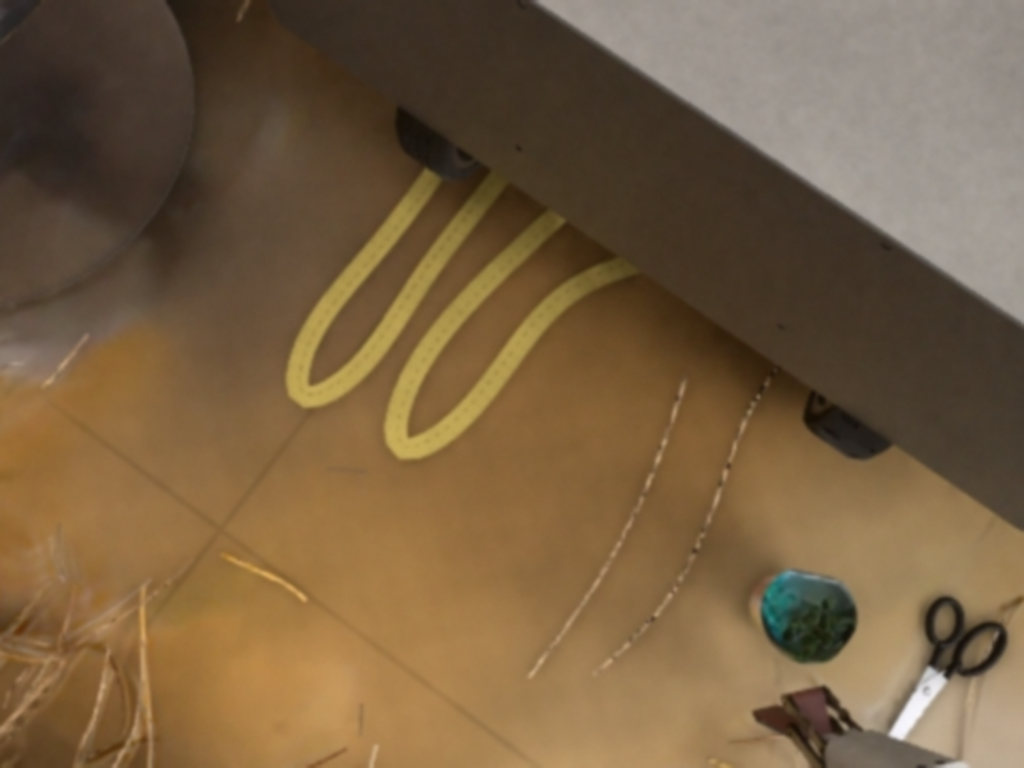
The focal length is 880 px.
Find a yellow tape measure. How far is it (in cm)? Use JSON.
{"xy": [402, 412], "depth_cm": 71.2}
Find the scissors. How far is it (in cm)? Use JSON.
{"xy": [924, 692], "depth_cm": 67.9}
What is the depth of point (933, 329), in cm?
36.7
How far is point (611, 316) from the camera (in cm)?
73.2
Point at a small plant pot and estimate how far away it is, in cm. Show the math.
Position in the image: (788, 598)
Edge pixels: (770, 576), (842, 648)
Apparent size = √((842 − 770)² + (648 − 576)²) = 102 px
Physical size ≈ 7.1 cm
Distance = focal length × physical size ÷ apparent size = 880 × 7.1 ÷ 102 = 61.3 cm
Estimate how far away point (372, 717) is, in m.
0.675
